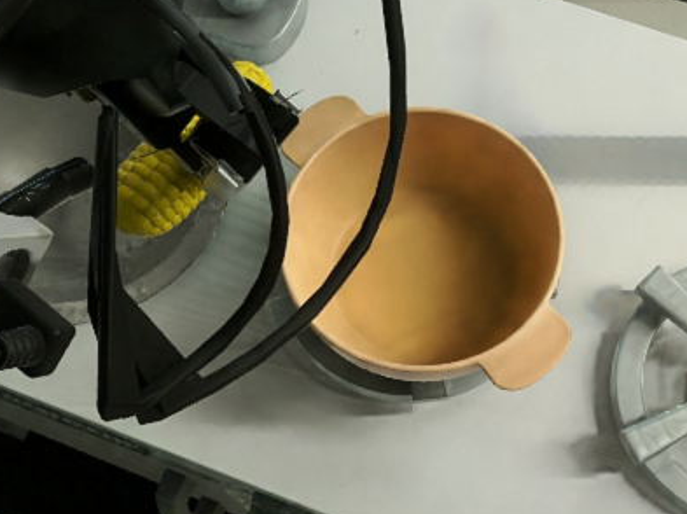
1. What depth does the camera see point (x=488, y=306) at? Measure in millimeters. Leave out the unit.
466
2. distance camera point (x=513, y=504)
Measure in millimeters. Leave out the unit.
466
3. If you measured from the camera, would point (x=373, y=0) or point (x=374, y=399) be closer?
point (x=374, y=399)
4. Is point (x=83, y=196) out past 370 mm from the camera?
Yes
